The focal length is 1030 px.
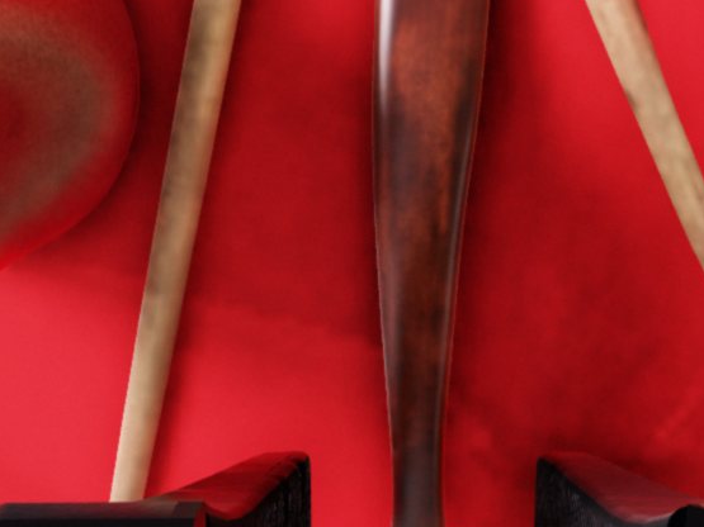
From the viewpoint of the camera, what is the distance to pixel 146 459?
0.177 m

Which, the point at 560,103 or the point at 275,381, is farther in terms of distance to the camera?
the point at 275,381

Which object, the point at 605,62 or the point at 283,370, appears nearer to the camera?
the point at 605,62

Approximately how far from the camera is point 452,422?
0.162 meters

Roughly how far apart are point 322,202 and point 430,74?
3.0cm

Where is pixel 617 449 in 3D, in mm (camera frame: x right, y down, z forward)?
(40, 28, 153)

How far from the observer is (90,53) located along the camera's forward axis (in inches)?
5.56

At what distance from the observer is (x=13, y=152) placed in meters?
0.123

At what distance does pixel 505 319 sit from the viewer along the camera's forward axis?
0.514 feet

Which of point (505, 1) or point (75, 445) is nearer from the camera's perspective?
point (505, 1)

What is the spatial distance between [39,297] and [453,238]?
74 millimetres

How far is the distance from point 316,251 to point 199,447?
4.2cm

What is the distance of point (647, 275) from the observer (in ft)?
0.479

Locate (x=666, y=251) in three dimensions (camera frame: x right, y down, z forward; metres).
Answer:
(0.044, -0.002, 0.143)

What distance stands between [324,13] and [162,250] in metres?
0.044

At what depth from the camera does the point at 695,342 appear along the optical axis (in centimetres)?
14.4

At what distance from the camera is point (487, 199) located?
15.2 centimetres

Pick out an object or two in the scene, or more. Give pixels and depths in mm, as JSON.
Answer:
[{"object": "wooden chopstick", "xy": [206, 88], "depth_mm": 152}, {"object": "dark brown wooden spoon", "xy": [423, 259], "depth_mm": 142}]
